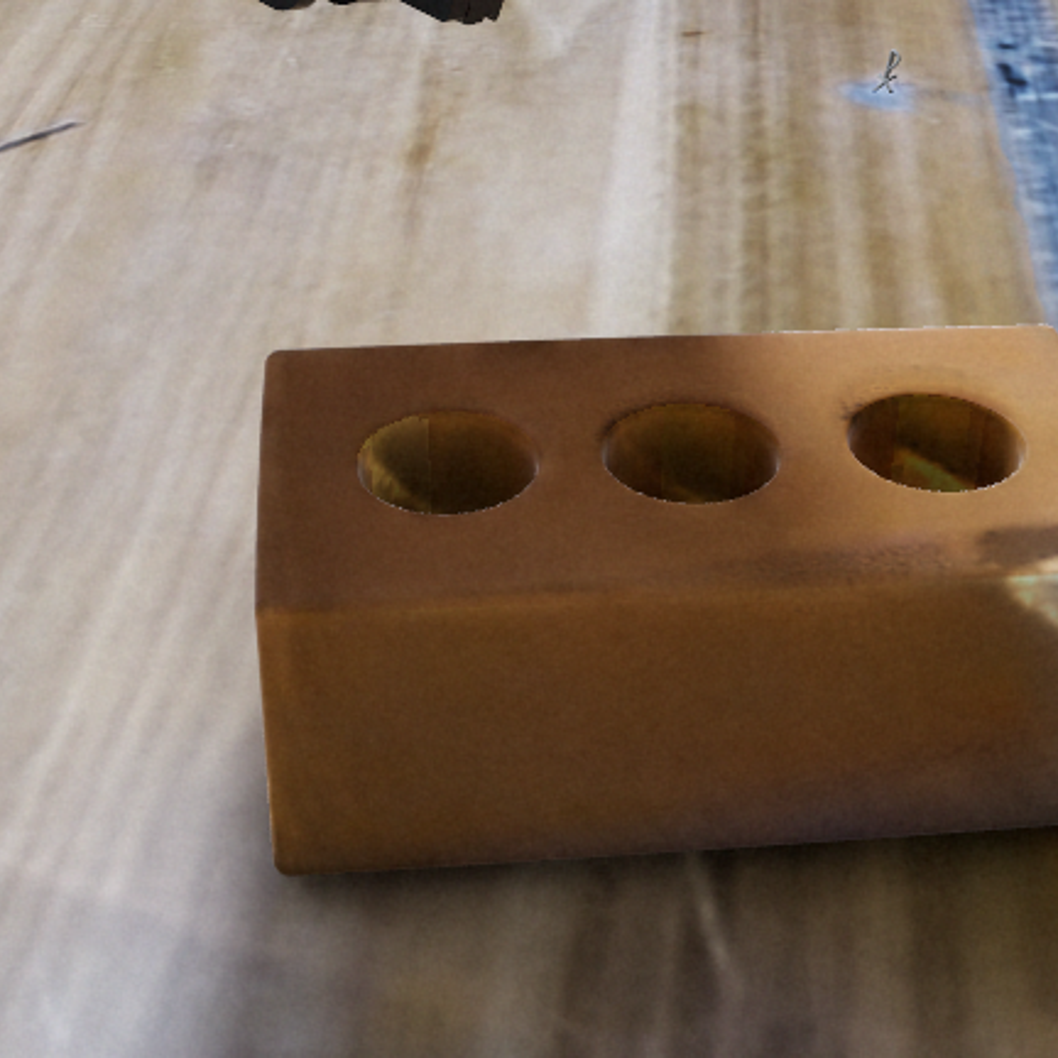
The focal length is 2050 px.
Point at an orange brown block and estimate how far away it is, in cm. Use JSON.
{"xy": [517, 576], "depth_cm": 21.7}
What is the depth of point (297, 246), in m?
0.355
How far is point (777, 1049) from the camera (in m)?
0.217
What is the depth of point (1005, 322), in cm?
34.1
